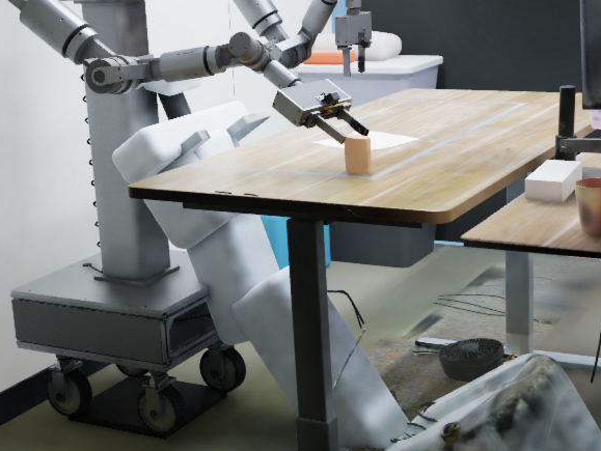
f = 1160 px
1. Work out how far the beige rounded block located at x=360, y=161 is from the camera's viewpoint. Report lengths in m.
2.48
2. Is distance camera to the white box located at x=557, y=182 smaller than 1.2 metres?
No.
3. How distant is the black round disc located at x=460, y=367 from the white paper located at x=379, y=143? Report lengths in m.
1.03
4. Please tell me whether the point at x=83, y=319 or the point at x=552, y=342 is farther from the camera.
point at x=552, y=342
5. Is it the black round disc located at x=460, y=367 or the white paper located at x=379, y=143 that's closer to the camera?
white paper
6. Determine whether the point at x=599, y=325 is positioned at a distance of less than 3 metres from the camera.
No.
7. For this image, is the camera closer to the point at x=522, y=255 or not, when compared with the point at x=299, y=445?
No.
